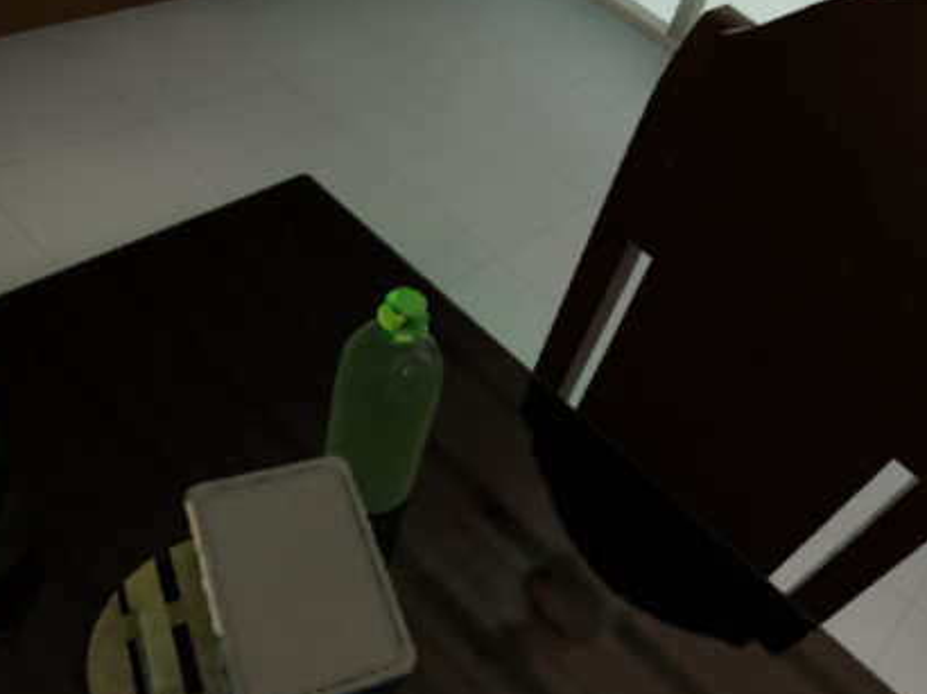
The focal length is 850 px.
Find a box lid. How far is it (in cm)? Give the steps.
Position in the image: (306, 561)
Edges: (208, 610), (386, 568)
Size in the image = √((386 - 208)² + (610 - 568)²) = 183 px
Physical size ≈ 11.3 cm
Distance from the camera = focal length · physical size / size in the image = 850 · 11.3 / 183 = 52.5 cm
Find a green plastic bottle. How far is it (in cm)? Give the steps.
Position in the image: (369, 428)
Edges: (330, 406), (429, 428)
Size in the image = √((429 - 330)² + (428 - 406)²) = 101 px
Physical size ≈ 7.4 cm
Distance from the camera = focal length · physical size / size in the image = 850 · 7.4 / 101 = 62.3 cm
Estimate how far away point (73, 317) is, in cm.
73.6
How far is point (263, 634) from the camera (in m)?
0.532
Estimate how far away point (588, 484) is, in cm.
77.7
